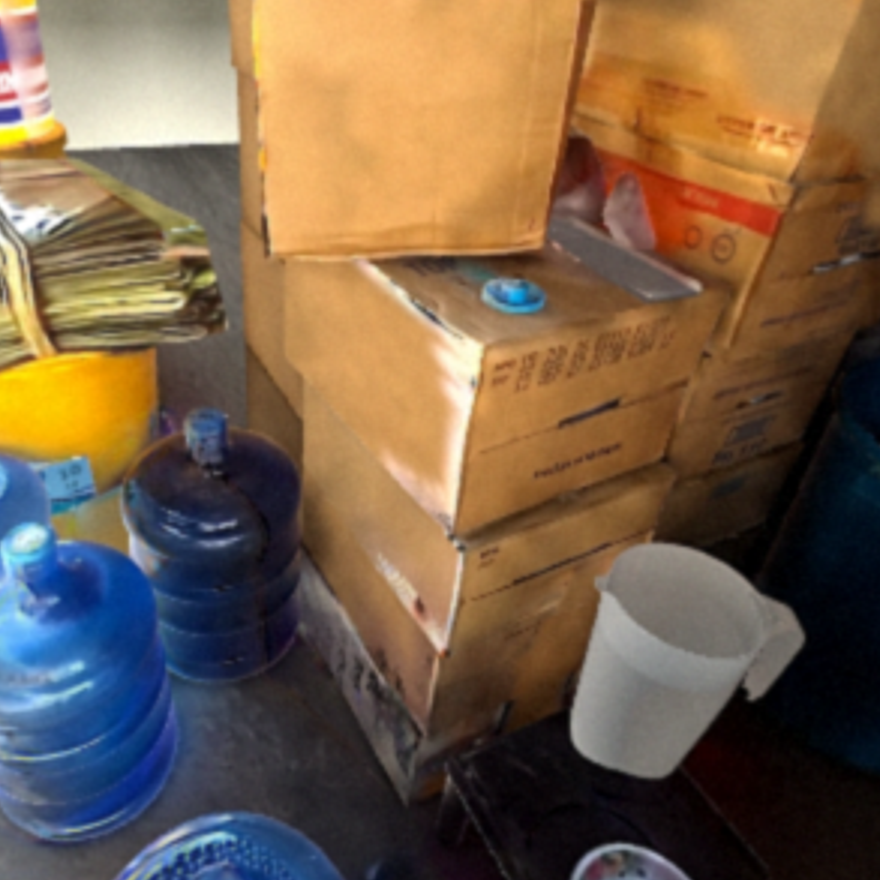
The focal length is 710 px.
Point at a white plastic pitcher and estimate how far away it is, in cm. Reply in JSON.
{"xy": [644, 668], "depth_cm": 76.5}
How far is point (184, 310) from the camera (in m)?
1.00
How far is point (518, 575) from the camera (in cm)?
78.9
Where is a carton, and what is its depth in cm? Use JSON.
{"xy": [584, 530], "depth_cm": 80.1}
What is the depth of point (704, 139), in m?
0.74
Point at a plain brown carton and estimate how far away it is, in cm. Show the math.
Location: (427, 136)
Edge pixels: (252, 69), (579, 88)
Size in pixels = √((579 − 252)² + (88 − 69)²) = 328 px
Actual size ≈ 30.1 cm
Depth = focal length × actual size ÷ size in pixels = 710 × 30.1 ÷ 328 = 65.2 cm
